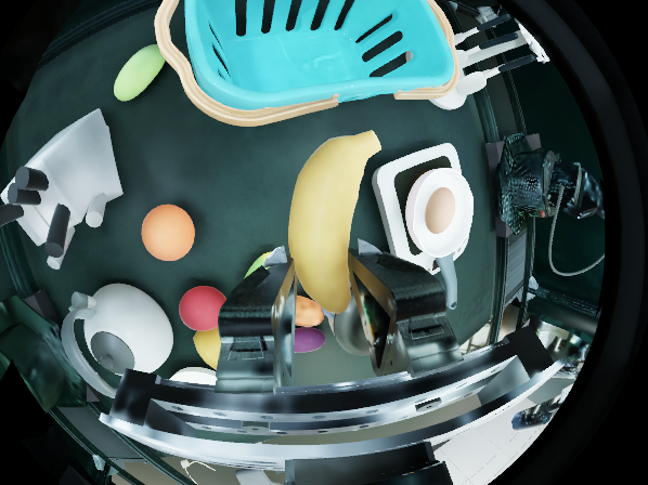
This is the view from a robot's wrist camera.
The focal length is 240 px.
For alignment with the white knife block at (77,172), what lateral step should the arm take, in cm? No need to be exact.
20 cm to the left
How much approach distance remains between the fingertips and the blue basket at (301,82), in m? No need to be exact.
0.21 m
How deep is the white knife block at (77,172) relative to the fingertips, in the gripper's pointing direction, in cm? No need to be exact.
4 cm
